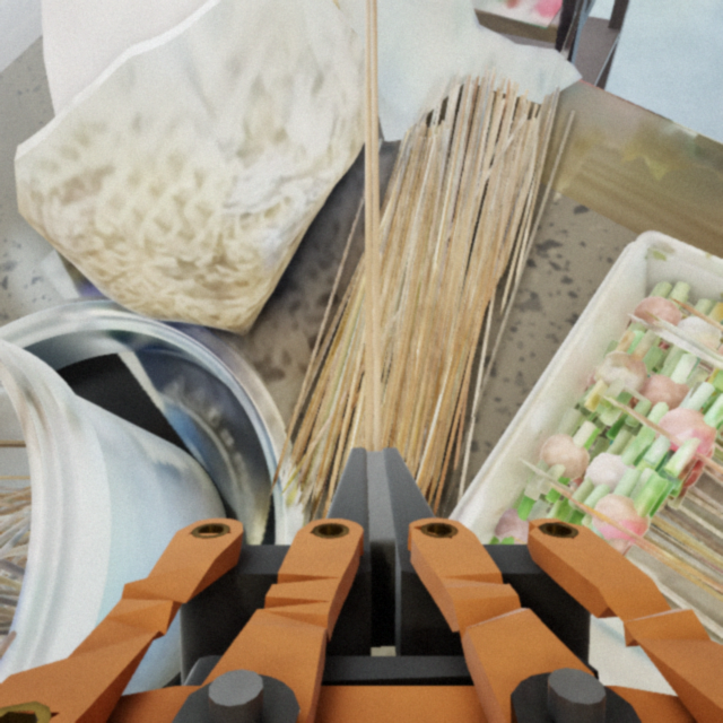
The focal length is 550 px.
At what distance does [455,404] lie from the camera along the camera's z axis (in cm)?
36.8

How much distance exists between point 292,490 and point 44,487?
0.177m

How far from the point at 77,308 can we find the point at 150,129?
0.612ft

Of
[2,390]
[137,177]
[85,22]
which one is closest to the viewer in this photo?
[137,177]

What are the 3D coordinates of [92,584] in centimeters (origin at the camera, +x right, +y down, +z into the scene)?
(-11.8, 9.7, 23.8)

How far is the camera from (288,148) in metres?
0.355

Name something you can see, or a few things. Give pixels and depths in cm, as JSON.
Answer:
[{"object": "skewer", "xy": [367, 441], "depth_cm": 16.8}]

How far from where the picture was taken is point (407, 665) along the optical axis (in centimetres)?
6.1

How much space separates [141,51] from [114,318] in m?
0.205

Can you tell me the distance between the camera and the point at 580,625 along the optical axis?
83mm

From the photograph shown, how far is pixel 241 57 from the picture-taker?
1.228 feet

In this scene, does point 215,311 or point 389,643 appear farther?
point 215,311

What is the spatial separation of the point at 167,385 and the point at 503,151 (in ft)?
1.124

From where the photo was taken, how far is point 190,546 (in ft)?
0.267

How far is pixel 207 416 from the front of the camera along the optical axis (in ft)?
1.540

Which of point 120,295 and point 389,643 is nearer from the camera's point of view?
point 389,643

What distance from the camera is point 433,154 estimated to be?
1.433 ft

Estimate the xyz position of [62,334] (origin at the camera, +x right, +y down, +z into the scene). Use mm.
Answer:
(-259, -23, 472)
